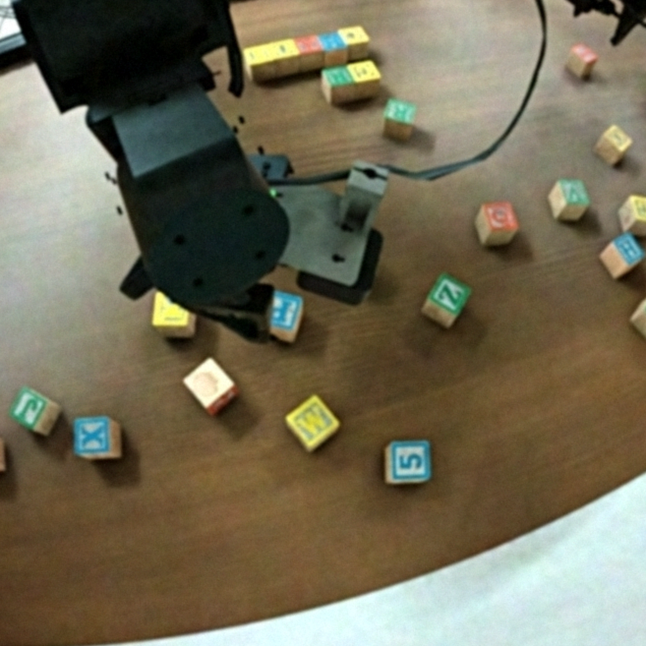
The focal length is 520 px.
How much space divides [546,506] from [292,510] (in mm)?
215

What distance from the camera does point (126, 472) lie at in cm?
40.0

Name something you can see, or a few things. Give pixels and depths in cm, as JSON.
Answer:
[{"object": "wooden block", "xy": [412, 467], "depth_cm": 38.4}, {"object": "yellow block", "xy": [314, 429], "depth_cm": 39.1}]

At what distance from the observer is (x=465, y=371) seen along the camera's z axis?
443 millimetres

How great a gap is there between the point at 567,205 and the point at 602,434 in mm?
225

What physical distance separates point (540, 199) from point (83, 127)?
0.529 metres

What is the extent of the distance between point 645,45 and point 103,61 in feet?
2.750

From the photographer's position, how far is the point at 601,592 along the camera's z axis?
0.588 ft

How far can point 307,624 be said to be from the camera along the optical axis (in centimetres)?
31.5

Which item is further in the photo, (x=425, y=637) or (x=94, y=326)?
(x=94, y=326)

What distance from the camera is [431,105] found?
557 millimetres

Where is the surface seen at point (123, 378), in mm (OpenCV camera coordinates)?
(-174, 50, 430)

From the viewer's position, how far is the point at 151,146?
0.158 metres

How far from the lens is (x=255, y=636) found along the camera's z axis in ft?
1.018

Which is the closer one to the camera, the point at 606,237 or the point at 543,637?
the point at 543,637

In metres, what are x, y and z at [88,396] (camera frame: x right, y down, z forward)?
(-0.204, 0.068, 0.422)

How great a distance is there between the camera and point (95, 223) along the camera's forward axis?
0.487 metres

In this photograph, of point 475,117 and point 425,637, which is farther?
point 475,117
